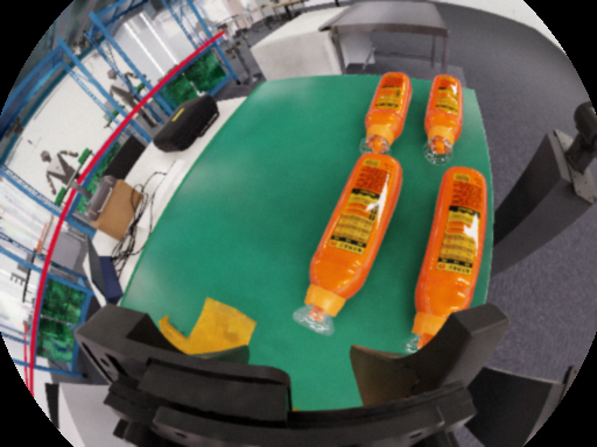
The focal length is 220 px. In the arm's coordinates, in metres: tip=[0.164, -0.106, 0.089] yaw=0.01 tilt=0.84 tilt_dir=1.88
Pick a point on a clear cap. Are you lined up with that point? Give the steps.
Clear cap: at (308, 314)
Spot straight below the gripper: (337, 339)
Offset right in the image ≈ -0.028 m
Offset up in the image ≈ 0.036 m
Image right, in the arm's axes = (cos(yaw), sin(yaw)) = (cos(0.01), sin(0.01)) = (1.000, 0.010)
Image up, in the arm's axes = (-sin(yaw), cos(yaw)) = (-0.010, 1.000)
Move = offset right × image right + offset up × image up = -0.028 × (1.000, 0.010) + 0.036 × (-0.010, 1.000) = (-0.028, 0.036) m
New position = tip + move = (0.164, -0.106) + (-0.028, 0.036) = (0.136, -0.070) m
Length of the move = √((-0.028)² + 0.036²) = 0.046 m
Lined up (within 0.02 m)? 0.046 ≥ 0.02, so no
